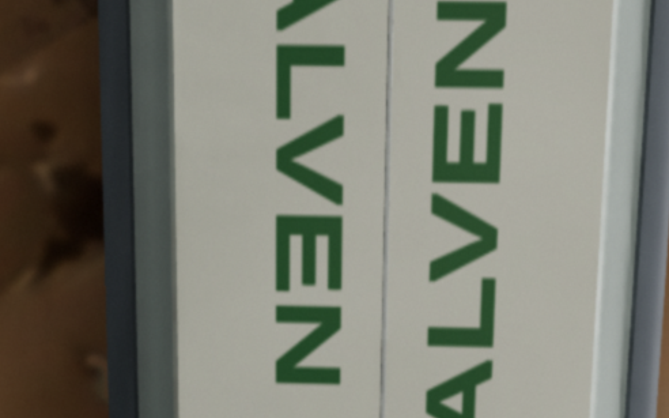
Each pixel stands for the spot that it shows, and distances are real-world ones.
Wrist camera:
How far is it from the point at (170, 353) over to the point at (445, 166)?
0.076 m

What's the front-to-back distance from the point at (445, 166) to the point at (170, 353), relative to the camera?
0.035 m

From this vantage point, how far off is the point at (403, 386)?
0.156 m

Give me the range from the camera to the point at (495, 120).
0.150 m

